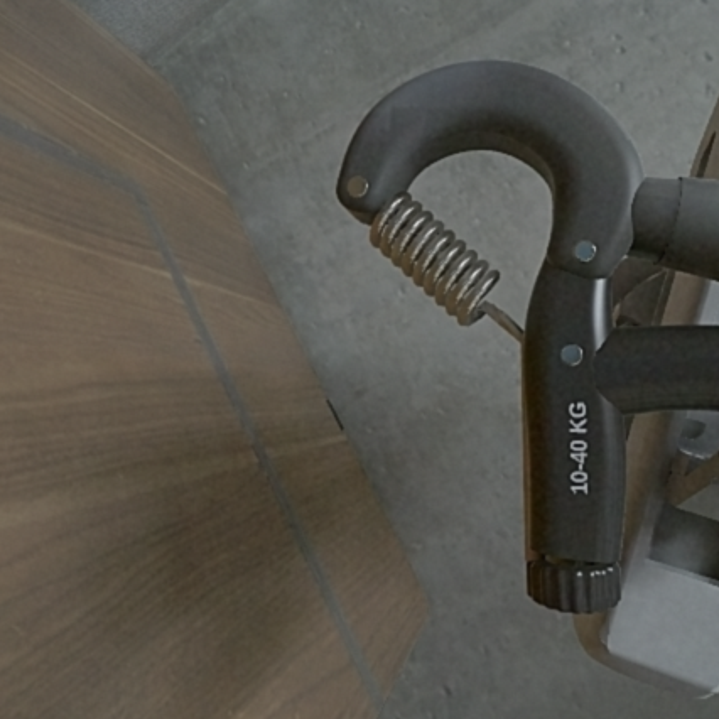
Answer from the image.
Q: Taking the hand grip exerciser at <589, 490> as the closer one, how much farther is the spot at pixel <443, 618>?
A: 57.1 cm
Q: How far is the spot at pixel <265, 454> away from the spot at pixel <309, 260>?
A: 31.5 cm
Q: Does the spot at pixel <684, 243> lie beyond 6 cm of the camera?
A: Yes
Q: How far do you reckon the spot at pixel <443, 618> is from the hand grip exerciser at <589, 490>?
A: 63.2 cm
